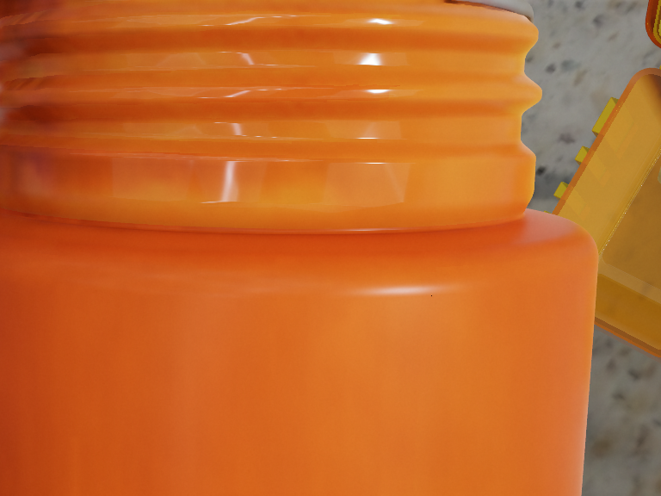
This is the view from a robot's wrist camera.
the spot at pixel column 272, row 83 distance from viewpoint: 5.3 cm
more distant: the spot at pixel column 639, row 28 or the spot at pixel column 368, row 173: the spot at pixel column 639, row 28
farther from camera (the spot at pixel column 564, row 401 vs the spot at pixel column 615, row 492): the spot at pixel column 615, row 492
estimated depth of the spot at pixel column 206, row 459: 5.1 cm
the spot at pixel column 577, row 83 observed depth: 17.3 cm
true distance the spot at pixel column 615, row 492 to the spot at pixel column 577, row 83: 7.2 cm
